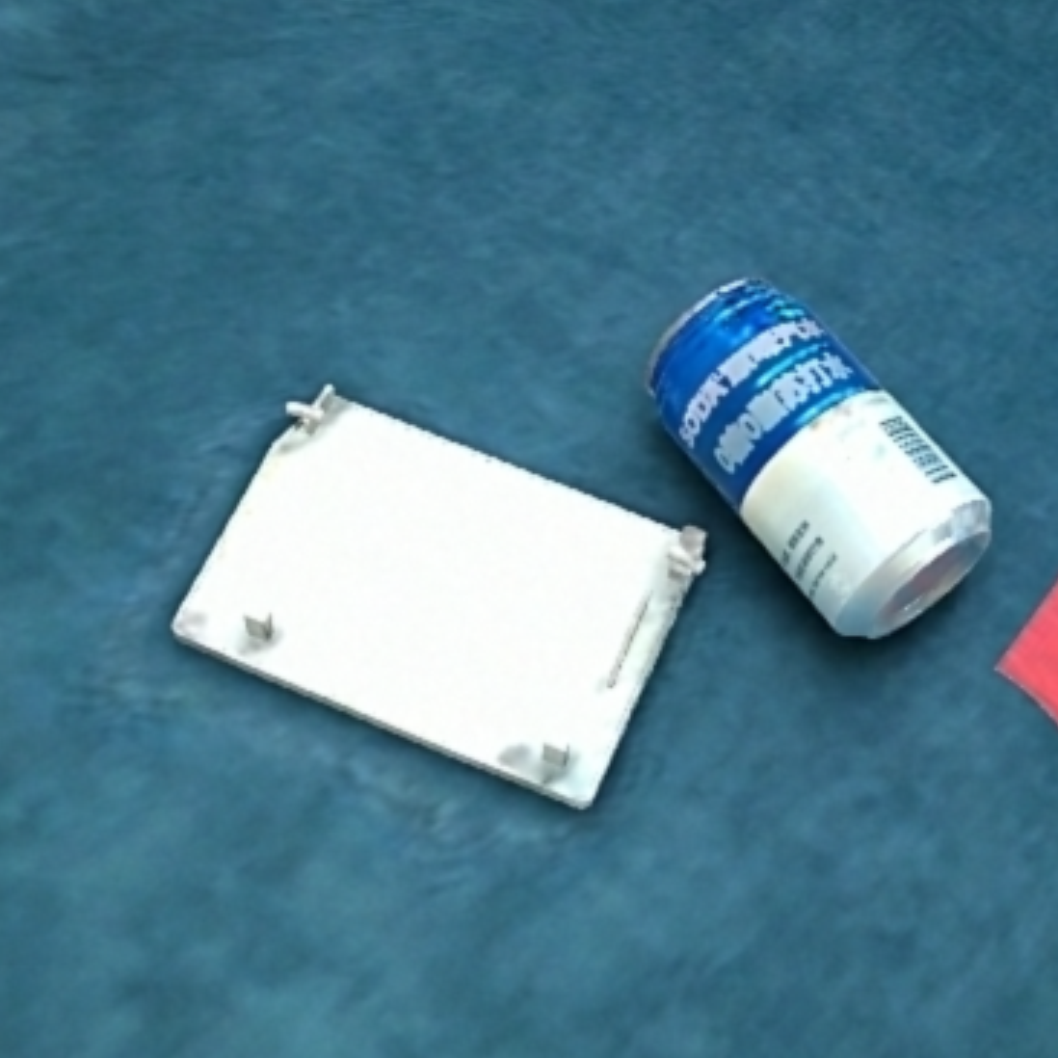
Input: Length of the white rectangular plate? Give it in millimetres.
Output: 149
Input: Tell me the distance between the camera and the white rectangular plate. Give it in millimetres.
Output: 504
